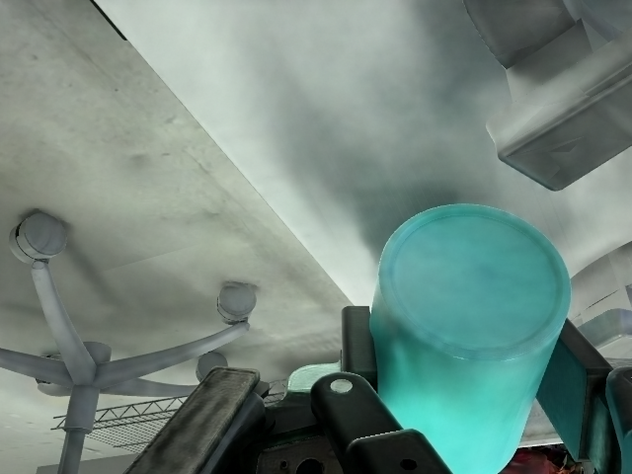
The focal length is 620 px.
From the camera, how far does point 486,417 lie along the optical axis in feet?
0.439

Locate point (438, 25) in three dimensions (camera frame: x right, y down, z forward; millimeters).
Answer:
(22, -38, 110)

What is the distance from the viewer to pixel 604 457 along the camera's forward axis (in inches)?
4.77

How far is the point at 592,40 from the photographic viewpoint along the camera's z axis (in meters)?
0.094

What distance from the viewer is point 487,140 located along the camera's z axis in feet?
0.450

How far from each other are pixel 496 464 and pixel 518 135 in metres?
0.099

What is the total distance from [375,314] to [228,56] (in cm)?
6.2

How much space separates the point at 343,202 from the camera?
15.7cm

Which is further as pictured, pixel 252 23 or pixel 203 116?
pixel 203 116

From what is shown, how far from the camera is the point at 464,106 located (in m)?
0.128

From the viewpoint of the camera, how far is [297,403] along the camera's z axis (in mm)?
121

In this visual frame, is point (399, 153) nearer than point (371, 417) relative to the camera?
No

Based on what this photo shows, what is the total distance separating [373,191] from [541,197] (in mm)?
43

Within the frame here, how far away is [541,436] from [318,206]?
1126 millimetres

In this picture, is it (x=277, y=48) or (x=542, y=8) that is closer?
(x=542, y=8)

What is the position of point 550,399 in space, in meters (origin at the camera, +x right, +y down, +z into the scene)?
(0.056, 0.038, 0.146)

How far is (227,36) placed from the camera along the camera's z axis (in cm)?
11.2
